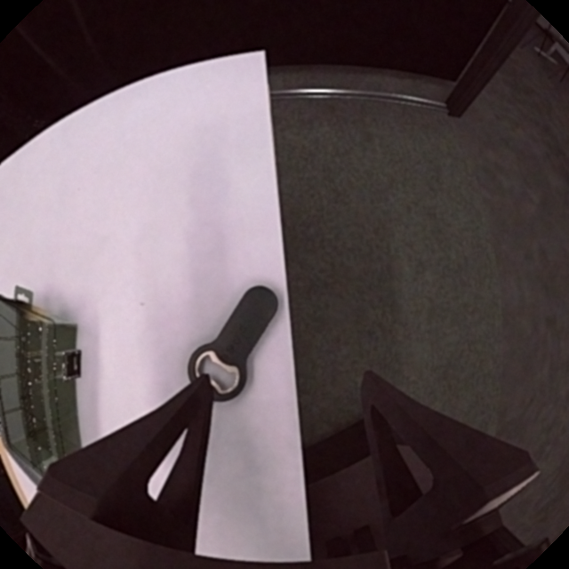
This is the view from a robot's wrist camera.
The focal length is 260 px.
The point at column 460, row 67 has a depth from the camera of 70.5 cm.
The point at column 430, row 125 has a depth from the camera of 86.7 cm.
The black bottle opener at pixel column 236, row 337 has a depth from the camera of 17.4 cm.
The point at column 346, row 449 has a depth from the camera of 61.5 cm.
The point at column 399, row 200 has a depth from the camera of 83.7 cm.
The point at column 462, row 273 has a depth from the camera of 80.7 cm.
